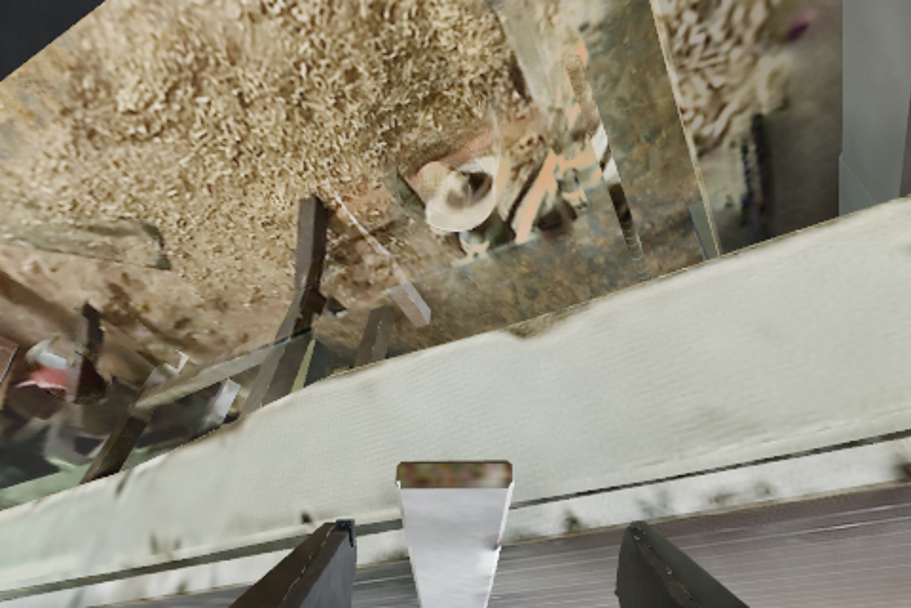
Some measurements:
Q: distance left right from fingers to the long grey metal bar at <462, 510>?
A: left by 0.4 centimetres
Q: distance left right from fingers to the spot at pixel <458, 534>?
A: left by 0.6 centimetres
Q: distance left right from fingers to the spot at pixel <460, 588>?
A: left by 0.7 centimetres
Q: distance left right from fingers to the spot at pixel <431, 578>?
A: left by 1.4 centimetres
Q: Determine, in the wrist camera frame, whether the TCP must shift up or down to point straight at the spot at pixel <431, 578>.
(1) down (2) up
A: 1
